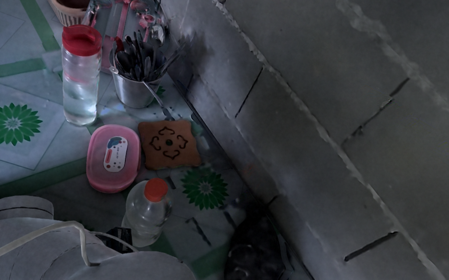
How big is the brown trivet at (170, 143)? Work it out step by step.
True size: about 14.5 cm
Endpoints: (141, 146), (195, 141)
Size in pixels = sqrt((195 - 141)^2 + (146 - 141)^2) = 54 px
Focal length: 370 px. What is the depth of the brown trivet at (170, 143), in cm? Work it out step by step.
Depth = focal length * true size / size in pixels = 370 * 14.5 / 54 = 99.4 cm
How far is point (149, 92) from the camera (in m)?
0.930
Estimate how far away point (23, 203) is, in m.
0.468
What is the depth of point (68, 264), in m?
0.303
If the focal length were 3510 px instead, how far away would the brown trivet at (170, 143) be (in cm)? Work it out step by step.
Depth = focal length * true size / size in pixels = 3510 * 14.5 / 54 = 942.5 cm
